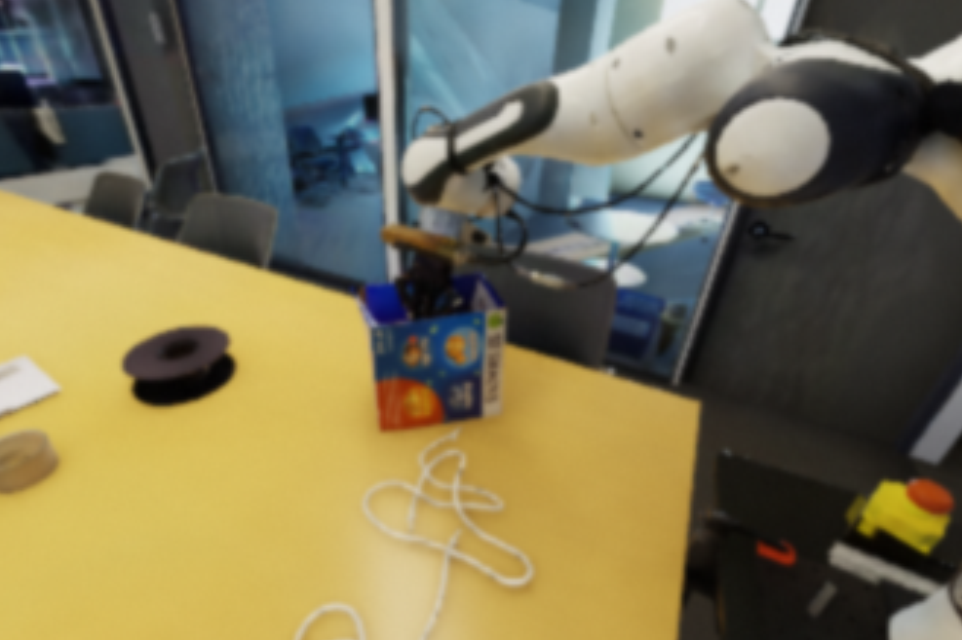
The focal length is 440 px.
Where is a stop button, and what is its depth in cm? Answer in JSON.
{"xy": [890, 524], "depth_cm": 54.2}
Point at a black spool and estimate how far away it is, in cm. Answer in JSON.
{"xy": [179, 372], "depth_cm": 85.9}
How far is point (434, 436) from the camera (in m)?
0.813
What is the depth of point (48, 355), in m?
1.023
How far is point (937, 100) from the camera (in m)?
0.265
